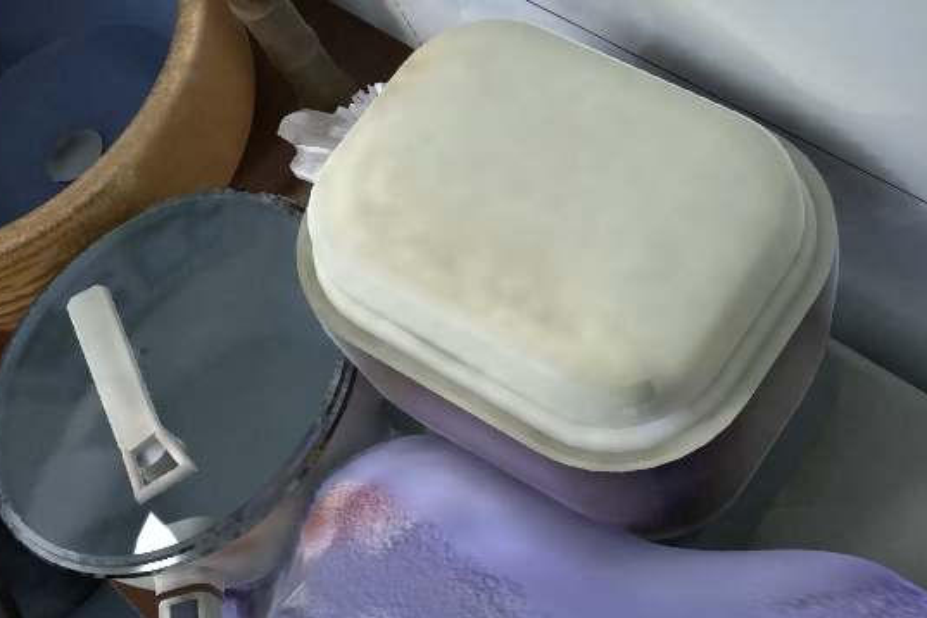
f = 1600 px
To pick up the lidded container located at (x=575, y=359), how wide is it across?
About 11.8in, judging by the image.

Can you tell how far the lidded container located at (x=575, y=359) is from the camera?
Looks like 32.2in.

